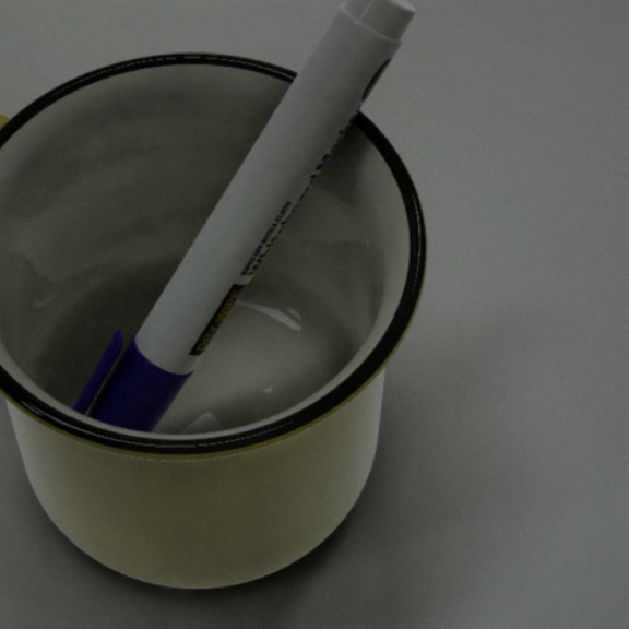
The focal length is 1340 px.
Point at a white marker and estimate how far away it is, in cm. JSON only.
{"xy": [305, 114], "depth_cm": 27.0}
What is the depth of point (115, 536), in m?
0.29
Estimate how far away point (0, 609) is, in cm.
31.8
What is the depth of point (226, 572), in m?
0.30
